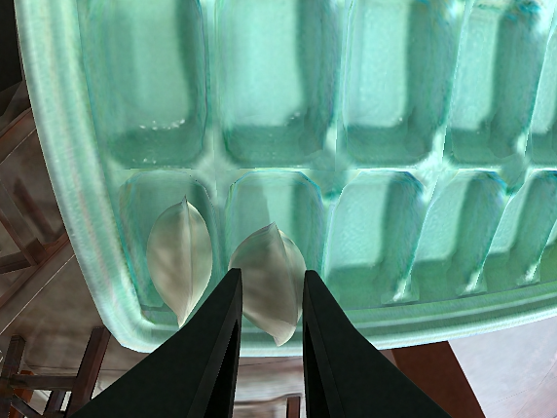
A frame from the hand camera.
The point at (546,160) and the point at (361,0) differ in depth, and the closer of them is the point at (361,0).
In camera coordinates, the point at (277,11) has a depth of 10 cm.
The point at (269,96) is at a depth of 11 cm.
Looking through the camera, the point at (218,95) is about 10 cm away.
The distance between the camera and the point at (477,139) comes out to 12 cm.
